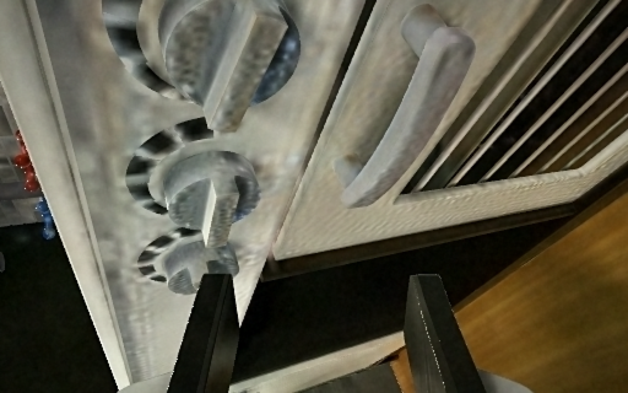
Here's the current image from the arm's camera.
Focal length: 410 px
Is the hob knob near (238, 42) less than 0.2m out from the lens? yes
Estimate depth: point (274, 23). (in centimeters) Maybe 10.1cm.
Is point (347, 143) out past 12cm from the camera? yes
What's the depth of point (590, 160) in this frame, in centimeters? 35.5cm from the camera.
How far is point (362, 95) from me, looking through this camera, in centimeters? Depth: 17.3cm.
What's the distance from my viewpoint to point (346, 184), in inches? Around 7.9in.
